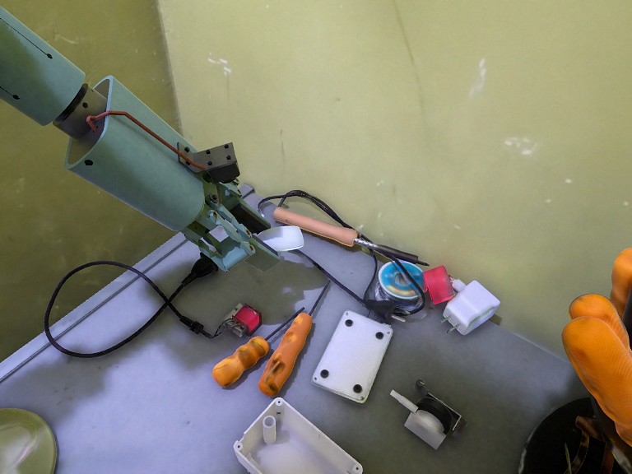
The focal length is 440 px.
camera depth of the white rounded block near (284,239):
449 mm.
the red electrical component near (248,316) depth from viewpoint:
466 mm.
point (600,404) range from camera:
222 mm.
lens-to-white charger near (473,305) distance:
473 mm.
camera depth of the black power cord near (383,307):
483 mm.
